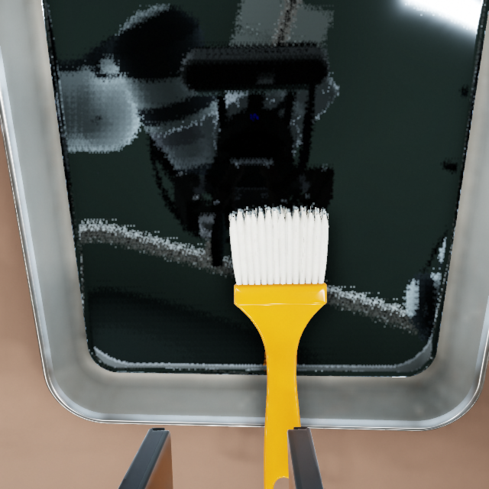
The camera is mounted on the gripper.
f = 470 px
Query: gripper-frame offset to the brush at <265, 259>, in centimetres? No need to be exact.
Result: right: 1cm, up: 6cm, forward: 7cm
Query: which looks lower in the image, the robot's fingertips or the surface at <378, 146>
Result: the robot's fingertips
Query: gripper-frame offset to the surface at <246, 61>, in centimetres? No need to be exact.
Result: right: 0cm, up: 14cm, forward: 6cm
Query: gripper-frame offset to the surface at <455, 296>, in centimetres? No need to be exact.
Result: right: 10cm, up: 4cm, forward: 8cm
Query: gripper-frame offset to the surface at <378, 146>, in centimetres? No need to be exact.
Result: right: 6cm, up: 11cm, forward: 7cm
